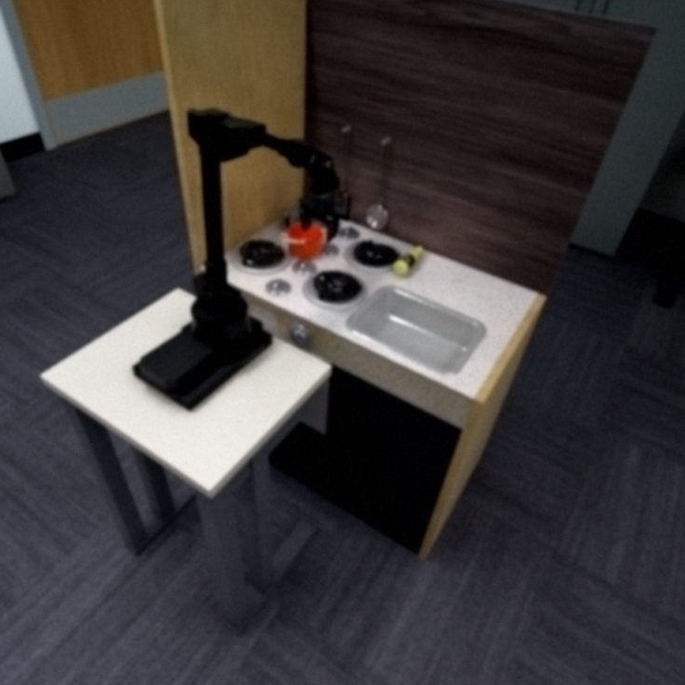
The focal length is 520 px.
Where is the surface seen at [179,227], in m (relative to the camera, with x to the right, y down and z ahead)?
(-0.757, -0.535, 2.406)

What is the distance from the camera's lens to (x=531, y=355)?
1.903 meters

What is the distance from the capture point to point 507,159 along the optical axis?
1.034m

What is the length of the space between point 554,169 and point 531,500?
0.908m

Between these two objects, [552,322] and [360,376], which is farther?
[552,322]

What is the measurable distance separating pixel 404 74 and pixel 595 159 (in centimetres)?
41.2

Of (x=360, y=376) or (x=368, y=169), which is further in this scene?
(x=368, y=169)

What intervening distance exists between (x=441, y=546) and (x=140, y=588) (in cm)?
74.0

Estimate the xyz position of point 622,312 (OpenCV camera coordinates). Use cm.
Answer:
(115.9, -12.4, 213.9)

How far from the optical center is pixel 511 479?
1.498 m

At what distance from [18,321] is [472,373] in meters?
1.673

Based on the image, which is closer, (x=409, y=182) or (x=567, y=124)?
(x=567, y=124)

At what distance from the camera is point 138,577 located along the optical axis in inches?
48.20

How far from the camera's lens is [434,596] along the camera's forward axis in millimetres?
1237

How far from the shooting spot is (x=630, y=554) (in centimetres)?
135.0

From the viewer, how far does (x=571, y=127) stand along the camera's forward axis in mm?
941

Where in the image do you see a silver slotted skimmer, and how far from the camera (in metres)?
(378, 219), 1.275 metres

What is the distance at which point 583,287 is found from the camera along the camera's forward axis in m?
2.259
